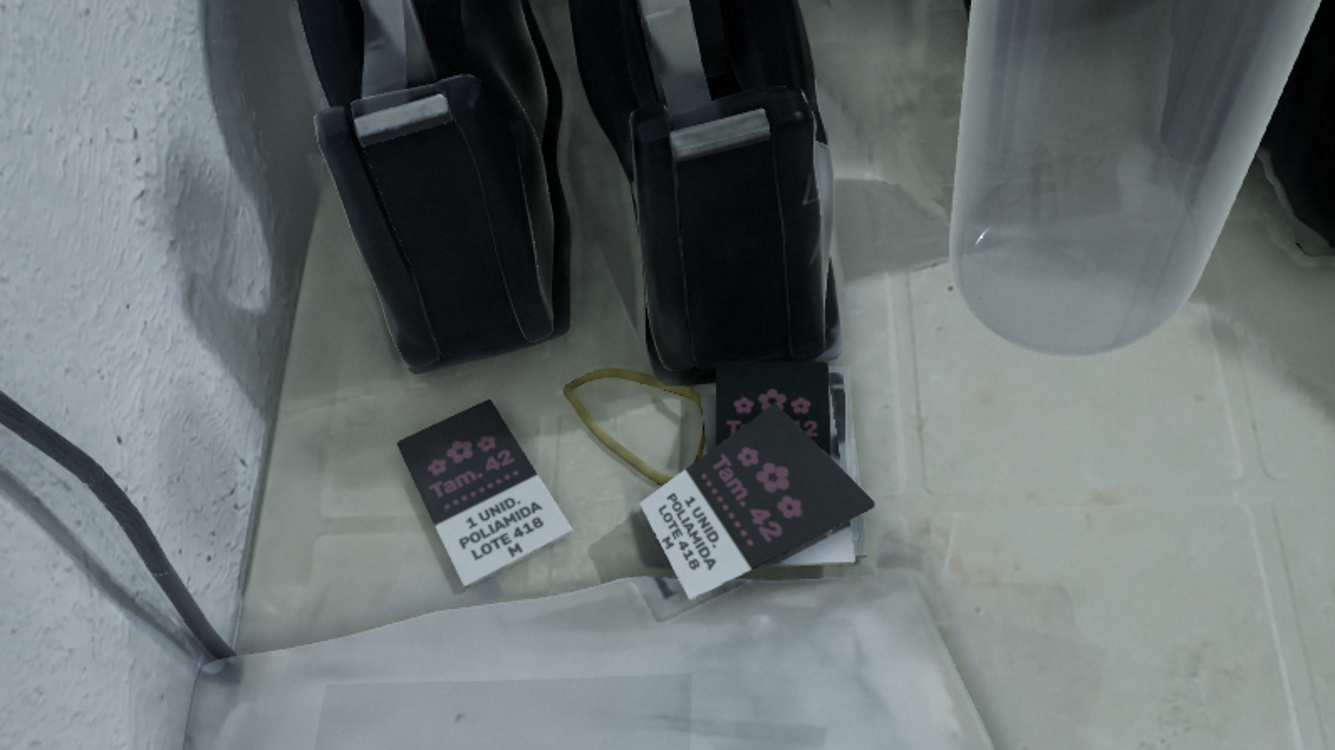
Teleop here, how wide is the tag seen at (758, 494) so I can set the jaws? Roughly is fine.
6 cm.

